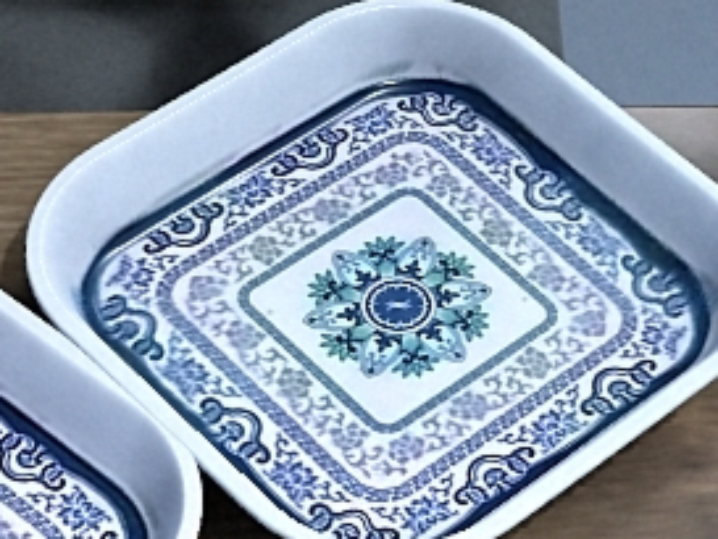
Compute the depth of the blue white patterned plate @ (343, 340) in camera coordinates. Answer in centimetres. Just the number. 65.8
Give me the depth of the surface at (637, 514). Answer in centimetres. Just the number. 63.4
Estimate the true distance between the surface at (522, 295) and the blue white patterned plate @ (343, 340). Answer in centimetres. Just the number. 4.7
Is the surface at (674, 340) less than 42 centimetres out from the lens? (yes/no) no
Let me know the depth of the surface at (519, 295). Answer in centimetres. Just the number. 66.8
